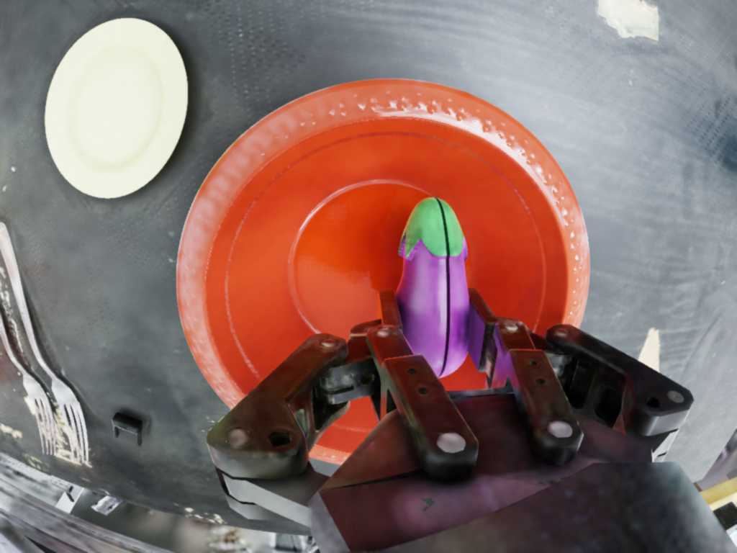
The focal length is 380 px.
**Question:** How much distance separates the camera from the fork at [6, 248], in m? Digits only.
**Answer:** 0.175

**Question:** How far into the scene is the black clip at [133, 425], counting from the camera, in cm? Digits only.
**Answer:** 21.6

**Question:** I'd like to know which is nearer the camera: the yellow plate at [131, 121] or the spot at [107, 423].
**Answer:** yellow plate at [131, 121]

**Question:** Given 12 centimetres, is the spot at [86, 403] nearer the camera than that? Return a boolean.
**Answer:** False

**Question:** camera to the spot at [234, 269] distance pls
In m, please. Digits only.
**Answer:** 0.151

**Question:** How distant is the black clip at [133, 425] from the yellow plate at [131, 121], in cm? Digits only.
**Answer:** 19.6

